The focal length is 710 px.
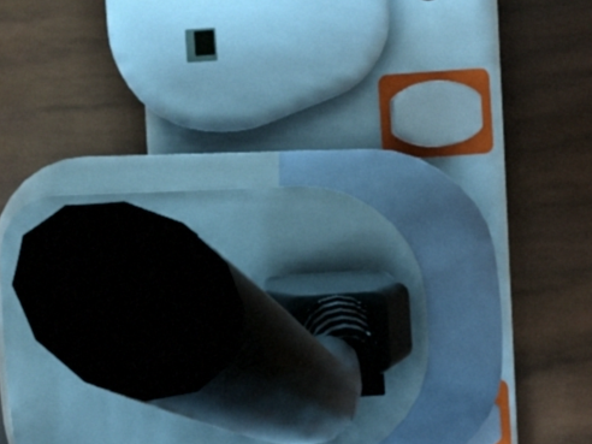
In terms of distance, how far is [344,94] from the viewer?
124 mm

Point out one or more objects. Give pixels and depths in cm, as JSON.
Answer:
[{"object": "black charging cable", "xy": [179, 330], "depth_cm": 2.3}]

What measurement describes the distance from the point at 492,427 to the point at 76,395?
0.072 metres

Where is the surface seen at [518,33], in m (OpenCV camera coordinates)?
(0.046, -0.039, 0.148)

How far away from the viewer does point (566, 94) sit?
0.486 ft

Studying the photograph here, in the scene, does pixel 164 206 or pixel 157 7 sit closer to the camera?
pixel 164 206

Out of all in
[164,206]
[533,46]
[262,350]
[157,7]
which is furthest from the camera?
[533,46]

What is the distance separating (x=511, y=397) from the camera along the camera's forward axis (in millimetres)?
126

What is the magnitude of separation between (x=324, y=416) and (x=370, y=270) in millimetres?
63

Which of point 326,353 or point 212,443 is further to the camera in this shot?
point 212,443

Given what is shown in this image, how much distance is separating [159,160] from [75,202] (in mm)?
12

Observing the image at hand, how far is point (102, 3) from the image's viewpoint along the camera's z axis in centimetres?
14.7

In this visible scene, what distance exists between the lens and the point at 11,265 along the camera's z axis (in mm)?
91

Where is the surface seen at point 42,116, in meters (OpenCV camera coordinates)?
(-0.053, -0.022, 0.148)

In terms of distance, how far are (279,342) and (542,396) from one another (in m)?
0.143

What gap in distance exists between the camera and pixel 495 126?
12.5 centimetres

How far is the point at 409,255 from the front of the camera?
0.292 ft

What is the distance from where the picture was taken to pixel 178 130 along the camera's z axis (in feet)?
0.406
